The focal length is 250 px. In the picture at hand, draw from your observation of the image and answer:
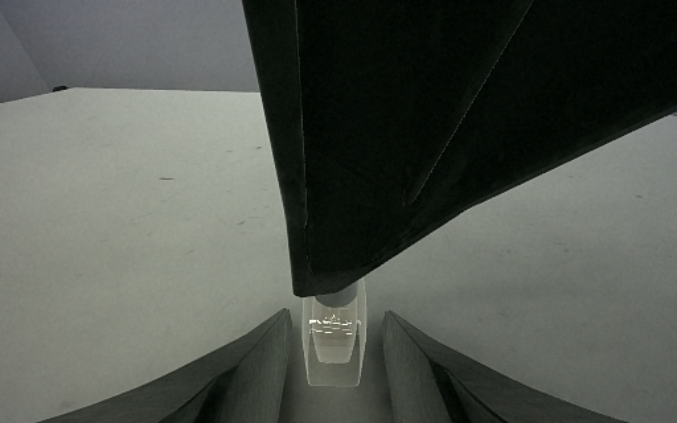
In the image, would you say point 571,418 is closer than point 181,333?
Yes

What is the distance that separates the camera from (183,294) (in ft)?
0.399

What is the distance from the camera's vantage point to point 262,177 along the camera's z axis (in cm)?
21.8

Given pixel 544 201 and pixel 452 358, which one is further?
pixel 544 201

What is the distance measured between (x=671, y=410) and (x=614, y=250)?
0.315ft

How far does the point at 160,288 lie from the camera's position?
0.124 metres

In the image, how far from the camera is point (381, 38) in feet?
0.101

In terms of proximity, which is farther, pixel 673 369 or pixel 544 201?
pixel 544 201

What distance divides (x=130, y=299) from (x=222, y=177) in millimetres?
121

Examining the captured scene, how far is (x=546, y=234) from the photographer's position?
0.538 feet

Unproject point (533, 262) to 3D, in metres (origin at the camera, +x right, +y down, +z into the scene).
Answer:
(0.113, 0.030, 0.144)

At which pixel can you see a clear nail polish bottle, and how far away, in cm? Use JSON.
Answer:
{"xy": [336, 357], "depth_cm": 7.7}

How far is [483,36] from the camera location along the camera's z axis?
25 mm

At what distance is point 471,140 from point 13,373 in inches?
6.66

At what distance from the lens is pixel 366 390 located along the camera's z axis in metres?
0.091

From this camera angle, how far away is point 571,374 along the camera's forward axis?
0.096 metres

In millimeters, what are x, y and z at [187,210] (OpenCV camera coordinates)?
(-108, 0, 176)

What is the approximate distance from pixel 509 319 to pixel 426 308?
38mm
